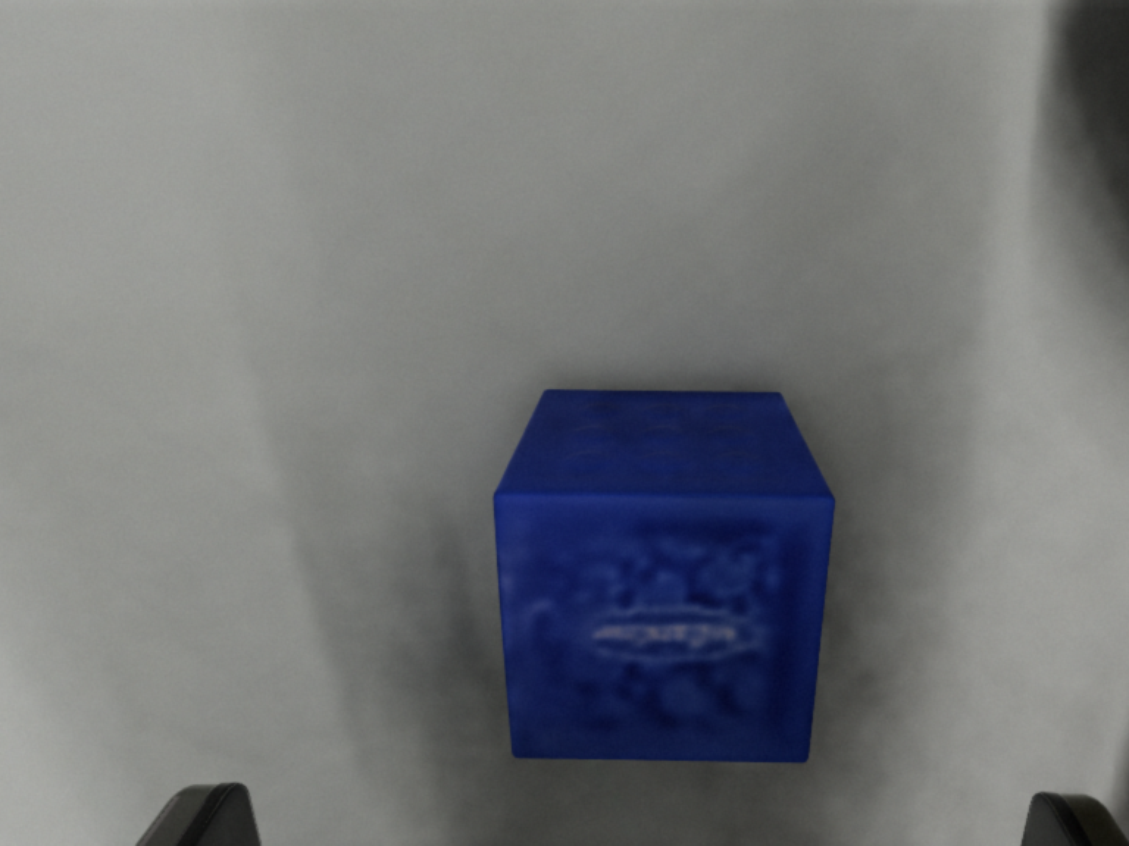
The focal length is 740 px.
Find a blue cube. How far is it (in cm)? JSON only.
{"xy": [604, 632], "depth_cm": 12.6}
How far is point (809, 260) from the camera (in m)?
0.16
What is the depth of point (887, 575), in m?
0.18
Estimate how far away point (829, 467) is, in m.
0.17
